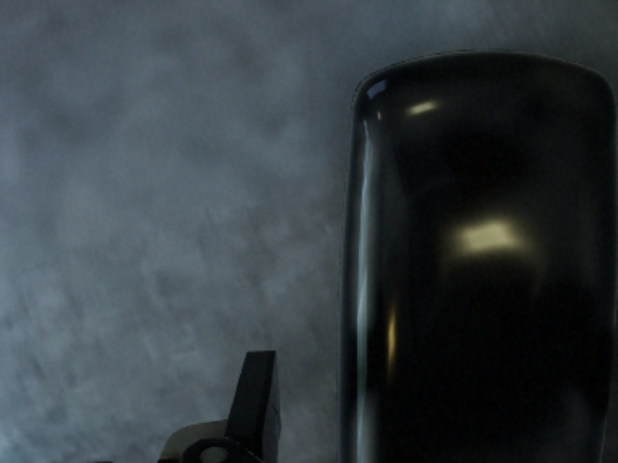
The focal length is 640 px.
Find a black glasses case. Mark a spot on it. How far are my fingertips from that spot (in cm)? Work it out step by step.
Where the fingertips would meet: at (445, 359), depth ≈ 16.5 cm
Black glasses case: at (493, 269), depth ≈ 13.4 cm
Ahead = object depth − fingertip depth = 13.4 − 16.5 = -3.1 cm
Right of the fingertips ≈ 0.4 cm
Down from the fingertips ≈ -2.5 cm
Distance = √(ahead² + right² + down²) = √((-3.1)² + 0.4² + (-2.5)²) = 4.0 cm
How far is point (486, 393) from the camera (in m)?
0.141
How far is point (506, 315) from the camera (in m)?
0.136
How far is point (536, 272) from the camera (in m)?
0.134
